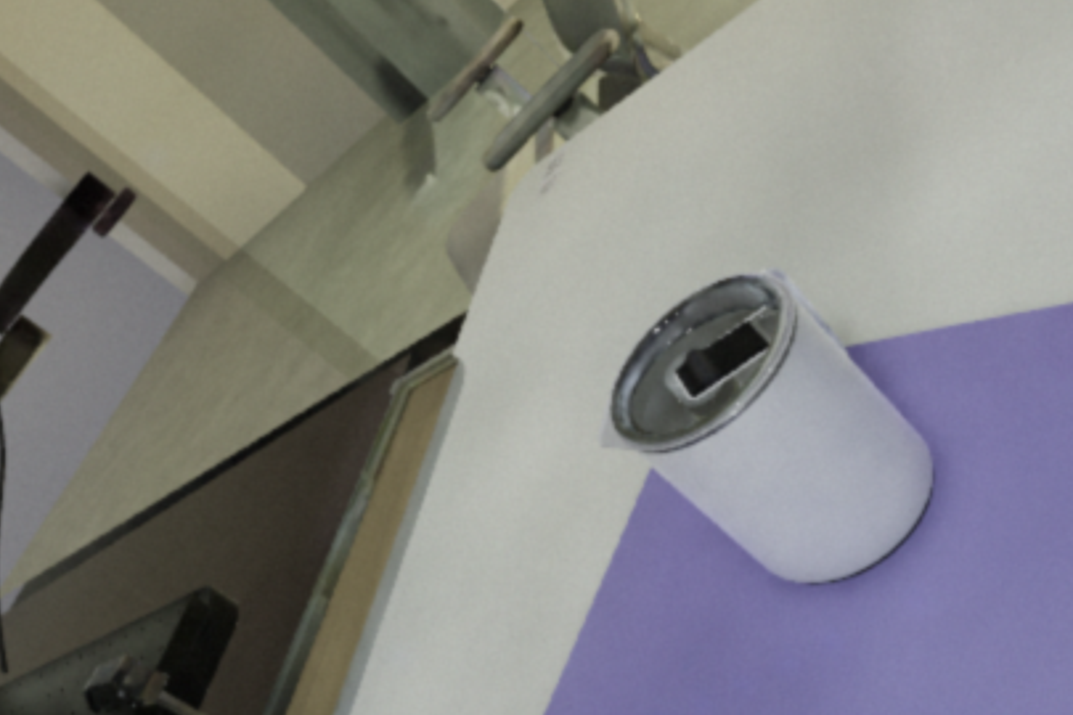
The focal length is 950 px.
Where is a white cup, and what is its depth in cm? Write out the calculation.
Pixel: (819, 448)
Edges: (722, 529), (861, 373)
Size in the image = sqrt((861 - 722)^2 + (529 - 373)^2) = 209 px
True size ≈ 8.0 cm
Distance from the camera = focal length * true size / size in the image = 950 * 8.0 / 209 = 36.4 cm
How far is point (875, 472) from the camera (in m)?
0.355
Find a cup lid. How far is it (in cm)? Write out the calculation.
Pixel: (679, 387)
Edges: (614, 447), (781, 281)
Size in the image = sqrt((781 - 614)^2 + (447 - 281)^2) = 235 px
True size ≈ 8.8 cm
Distance from the camera = focal length * true size / size in the image = 950 * 8.8 / 235 = 35.6 cm
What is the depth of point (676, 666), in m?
0.419
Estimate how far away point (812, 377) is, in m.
0.339
